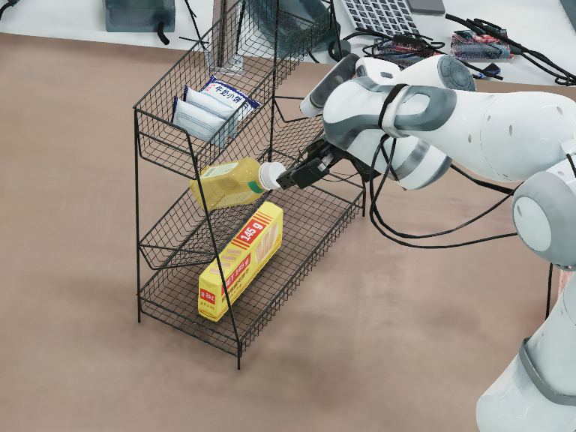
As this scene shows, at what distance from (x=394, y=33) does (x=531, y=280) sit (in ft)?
2.02

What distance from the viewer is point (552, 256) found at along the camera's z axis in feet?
8.36

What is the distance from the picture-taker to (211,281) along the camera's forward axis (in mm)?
3262

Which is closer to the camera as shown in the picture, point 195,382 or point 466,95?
point 466,95

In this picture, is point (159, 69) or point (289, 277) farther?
point (159, 69)

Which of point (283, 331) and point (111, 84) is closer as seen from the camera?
point (283, 331)

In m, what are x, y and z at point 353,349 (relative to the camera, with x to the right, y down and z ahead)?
(0.100, 0.202, 3.317)

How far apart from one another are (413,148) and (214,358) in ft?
1.91

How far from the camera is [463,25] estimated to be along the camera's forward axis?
390.1 centimetres

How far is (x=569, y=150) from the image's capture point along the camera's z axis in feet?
8.50

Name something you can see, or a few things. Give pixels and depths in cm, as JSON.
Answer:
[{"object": "wire shelf", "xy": [136, 135], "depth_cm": 304.5}]

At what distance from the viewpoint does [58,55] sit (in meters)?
3.75

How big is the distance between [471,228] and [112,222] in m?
0.58

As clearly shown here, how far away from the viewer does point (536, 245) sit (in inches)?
100.35

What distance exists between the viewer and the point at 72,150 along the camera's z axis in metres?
3.59

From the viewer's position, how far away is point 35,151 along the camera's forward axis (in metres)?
3.58

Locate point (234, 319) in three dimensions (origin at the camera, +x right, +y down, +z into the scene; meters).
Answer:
(-0.081, 0.157, 3.319)

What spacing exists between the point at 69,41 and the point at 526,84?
2.597ft
